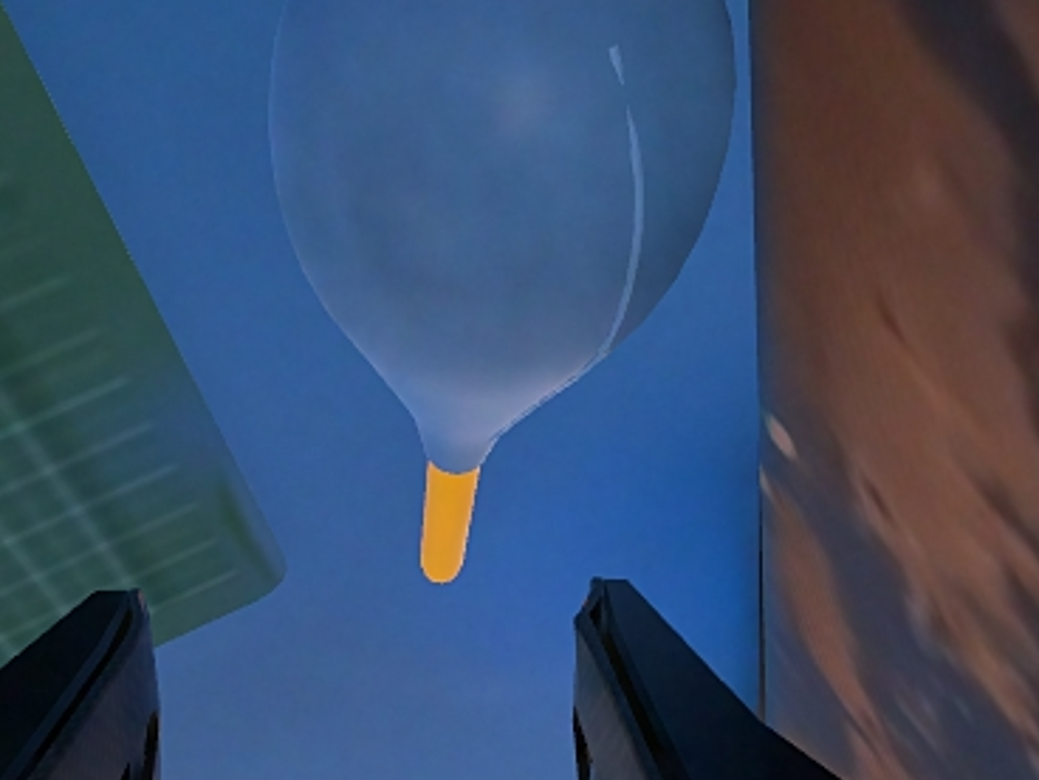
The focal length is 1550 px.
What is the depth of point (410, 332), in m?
0.152
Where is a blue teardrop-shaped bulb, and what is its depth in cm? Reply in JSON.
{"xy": [512, 224], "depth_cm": 13.6}
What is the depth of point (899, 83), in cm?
15.4
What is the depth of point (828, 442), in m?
0.222
